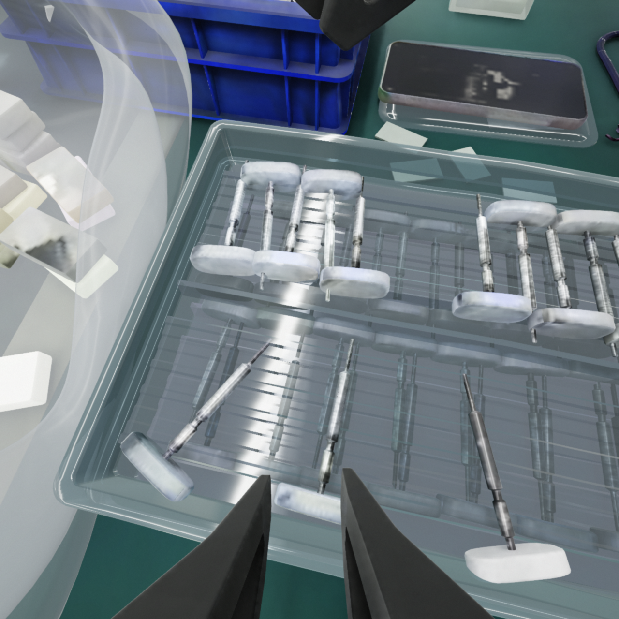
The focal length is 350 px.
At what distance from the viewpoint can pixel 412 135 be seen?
0.29 metres

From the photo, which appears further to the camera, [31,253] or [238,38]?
[238,38]

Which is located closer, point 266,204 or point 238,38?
point 266,204

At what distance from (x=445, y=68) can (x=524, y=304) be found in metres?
0.25

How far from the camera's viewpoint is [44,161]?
24.3 cm

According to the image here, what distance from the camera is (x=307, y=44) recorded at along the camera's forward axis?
0.23 meters

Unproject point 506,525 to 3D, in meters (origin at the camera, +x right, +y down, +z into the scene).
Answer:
(0.081, 0.089, 0.143)

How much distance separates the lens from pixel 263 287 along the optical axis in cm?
19.1

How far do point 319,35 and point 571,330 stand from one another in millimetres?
227

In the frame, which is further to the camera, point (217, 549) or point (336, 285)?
point (336, 285)

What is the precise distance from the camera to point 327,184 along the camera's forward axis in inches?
8.19

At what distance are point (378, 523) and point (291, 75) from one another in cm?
27.1

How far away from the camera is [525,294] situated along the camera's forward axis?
0.19m

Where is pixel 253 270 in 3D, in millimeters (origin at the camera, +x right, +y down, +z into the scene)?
(-31, -22, 194)

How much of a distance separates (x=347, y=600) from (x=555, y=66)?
1.363 ft

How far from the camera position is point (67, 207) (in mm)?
226

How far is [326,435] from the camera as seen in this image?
0.16 metres
